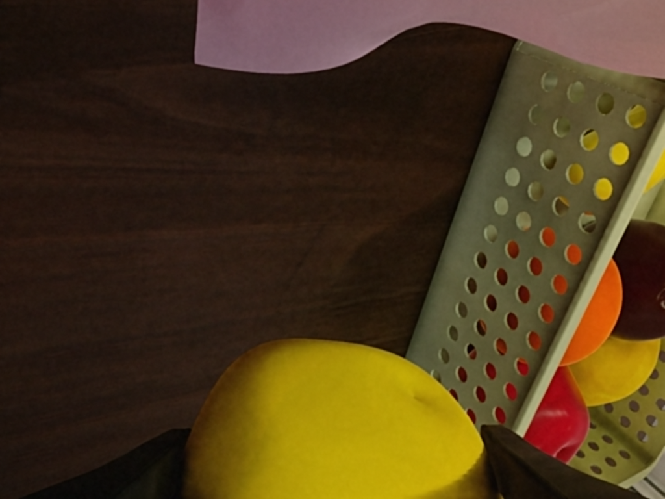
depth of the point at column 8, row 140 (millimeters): 205
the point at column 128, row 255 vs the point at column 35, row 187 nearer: point at column 35, row 187
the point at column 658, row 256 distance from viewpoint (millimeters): 368
